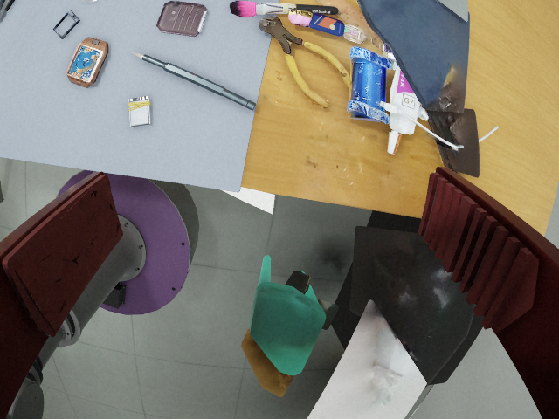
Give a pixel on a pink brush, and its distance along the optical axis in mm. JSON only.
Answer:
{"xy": [245, 8], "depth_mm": 243}

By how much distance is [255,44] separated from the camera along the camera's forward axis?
0.26 metres

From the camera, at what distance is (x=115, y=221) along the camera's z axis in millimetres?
76

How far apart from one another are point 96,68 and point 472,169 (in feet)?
1.62

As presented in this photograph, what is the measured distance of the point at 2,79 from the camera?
211 mm

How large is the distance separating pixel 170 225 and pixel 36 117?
64.1cm

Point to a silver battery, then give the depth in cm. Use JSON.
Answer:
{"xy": [137, 116], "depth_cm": 25.9}

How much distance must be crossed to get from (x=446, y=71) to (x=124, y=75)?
0.37 metres

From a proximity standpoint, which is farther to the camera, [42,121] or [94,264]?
[42,121]

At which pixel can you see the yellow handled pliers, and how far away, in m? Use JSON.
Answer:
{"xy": [265, 23], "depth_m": 0.248}

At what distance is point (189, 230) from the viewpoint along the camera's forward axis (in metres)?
0.90

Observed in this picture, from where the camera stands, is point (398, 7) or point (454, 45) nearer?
point (398, 7)

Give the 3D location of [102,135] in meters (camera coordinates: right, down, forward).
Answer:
(-0.194, -0.081, 0.261)

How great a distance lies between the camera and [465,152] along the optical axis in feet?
1.07

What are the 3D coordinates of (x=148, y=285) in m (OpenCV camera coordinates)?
(-0.459, 0.268, 0.896)

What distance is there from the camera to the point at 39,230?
44mm

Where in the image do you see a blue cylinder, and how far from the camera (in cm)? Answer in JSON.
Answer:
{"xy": [364, 92], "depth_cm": 26.6}

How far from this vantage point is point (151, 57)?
0.24m

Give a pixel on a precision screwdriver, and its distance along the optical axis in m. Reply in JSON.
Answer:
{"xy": [214, 88], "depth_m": 0.260}

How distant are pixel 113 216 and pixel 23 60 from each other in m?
0.36

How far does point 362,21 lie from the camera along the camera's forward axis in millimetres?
269

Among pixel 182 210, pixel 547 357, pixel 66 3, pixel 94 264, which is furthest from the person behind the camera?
pixel 182 210
